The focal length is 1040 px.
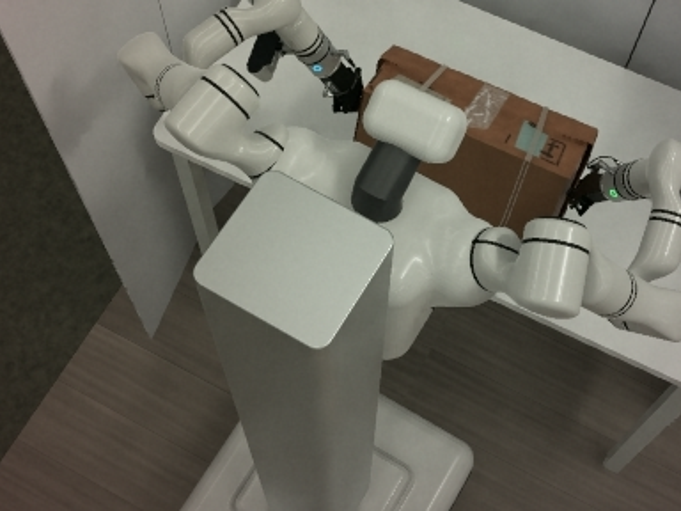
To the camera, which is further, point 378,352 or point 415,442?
point 415,442

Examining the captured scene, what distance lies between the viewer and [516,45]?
2.184 meters

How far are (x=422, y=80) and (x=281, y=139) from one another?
1.709ft

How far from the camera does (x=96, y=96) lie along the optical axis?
1905mm

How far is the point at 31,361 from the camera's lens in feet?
8.764

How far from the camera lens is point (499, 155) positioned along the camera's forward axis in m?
1.719

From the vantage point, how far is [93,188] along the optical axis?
202.2 cm

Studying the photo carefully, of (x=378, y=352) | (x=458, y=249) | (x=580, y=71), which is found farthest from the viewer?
(x=580, y=71)

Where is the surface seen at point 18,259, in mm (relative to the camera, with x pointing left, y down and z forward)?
(860, 12, 2790)

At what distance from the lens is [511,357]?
2674mm

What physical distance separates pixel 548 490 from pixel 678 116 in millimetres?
971

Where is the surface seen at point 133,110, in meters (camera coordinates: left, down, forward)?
(0.415, -0.291, 2.097)

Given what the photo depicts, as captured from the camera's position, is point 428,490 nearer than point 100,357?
Yes

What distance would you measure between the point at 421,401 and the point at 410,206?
137.1cm

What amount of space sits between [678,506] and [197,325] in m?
1.281

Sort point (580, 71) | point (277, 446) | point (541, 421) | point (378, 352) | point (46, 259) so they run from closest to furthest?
point (378, 352) < point (277, 446) < point (580, 71) < point (541, 421) < point (46, 259)

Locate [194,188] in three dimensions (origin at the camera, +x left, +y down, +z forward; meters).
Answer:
(0.323, -0.147, 2.298)

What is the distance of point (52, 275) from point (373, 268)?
1848mm

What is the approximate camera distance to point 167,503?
2522mm

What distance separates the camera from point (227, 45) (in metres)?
1.553

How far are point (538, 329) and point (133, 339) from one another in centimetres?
105.0

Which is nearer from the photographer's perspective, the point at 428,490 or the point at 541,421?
the point at 428,490

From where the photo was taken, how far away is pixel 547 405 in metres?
2.620
